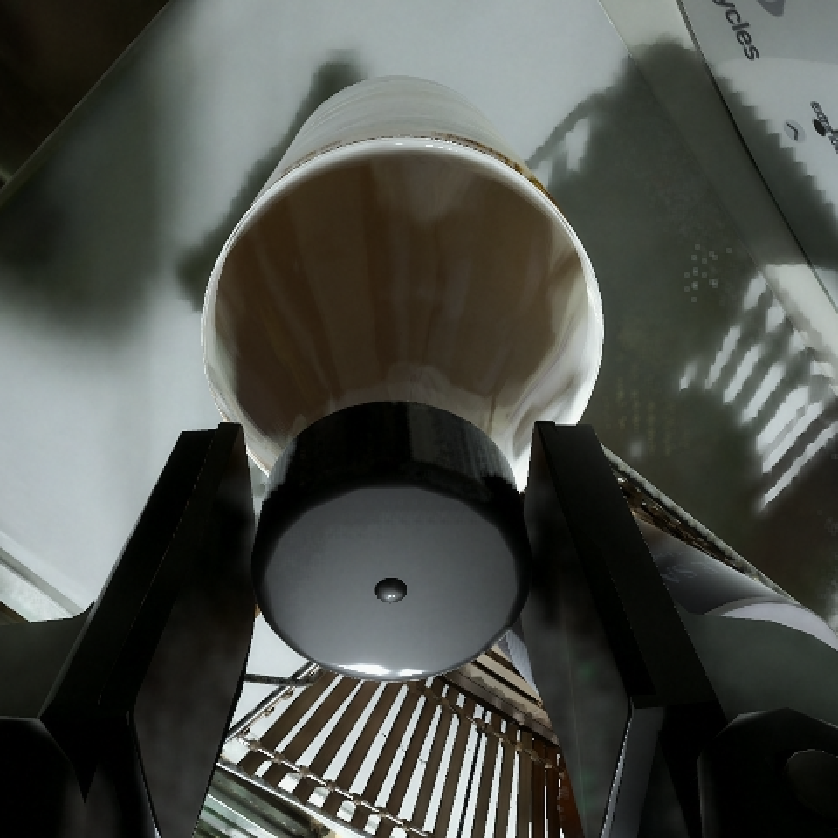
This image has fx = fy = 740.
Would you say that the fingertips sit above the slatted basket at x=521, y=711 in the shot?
Yes

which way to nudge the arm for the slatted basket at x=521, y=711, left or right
Right

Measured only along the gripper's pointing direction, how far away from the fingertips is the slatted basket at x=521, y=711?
24.1cm

